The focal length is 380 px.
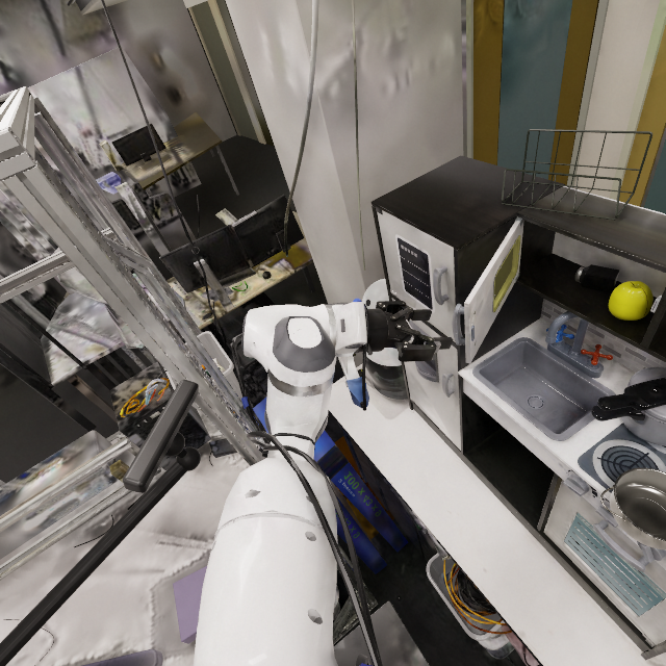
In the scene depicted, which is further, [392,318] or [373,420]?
[373,420]

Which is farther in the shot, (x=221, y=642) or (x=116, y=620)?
(x=116, y=620)

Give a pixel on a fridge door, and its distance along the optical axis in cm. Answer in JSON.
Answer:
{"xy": [443, 398], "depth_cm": 118.1}

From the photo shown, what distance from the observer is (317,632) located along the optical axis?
270 millimetres

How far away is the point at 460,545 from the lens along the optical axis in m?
1.16

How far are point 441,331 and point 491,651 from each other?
50.94 inches

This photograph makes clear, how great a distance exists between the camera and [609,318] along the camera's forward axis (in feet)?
2.38

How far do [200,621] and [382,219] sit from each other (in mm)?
853

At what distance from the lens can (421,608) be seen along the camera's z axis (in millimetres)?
1792

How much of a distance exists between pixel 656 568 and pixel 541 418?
0.32 metres

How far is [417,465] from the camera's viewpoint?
4.492 ft

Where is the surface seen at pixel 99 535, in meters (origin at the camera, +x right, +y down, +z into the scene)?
(-0.991, 0.859, 1.630)

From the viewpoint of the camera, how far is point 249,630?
253 millimetres

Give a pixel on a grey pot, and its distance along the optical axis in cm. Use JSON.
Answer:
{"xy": [646, 432], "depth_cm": 73.4}

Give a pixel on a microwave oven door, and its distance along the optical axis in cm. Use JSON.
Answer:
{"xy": [490, 299], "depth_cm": 72.4}

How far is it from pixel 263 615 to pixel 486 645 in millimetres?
1429

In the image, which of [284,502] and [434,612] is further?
[434,612]

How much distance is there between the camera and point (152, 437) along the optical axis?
1.764 ft

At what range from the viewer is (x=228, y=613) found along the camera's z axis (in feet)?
0.86

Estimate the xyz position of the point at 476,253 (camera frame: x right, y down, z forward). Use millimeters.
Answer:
(286, -159, 768)
